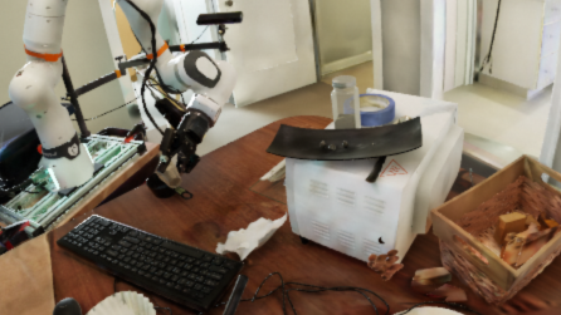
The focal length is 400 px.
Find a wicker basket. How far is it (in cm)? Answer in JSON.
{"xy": [462, 221], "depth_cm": 67.2}
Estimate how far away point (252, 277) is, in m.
0.73
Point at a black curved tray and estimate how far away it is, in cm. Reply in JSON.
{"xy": [413, 134], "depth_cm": 62.5}
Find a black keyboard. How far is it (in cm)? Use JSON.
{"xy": [195, 280], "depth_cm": 71.6}
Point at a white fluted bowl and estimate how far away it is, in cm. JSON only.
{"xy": [138, 314], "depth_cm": 67.5}
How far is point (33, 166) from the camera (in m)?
1.18
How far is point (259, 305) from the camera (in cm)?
67.3
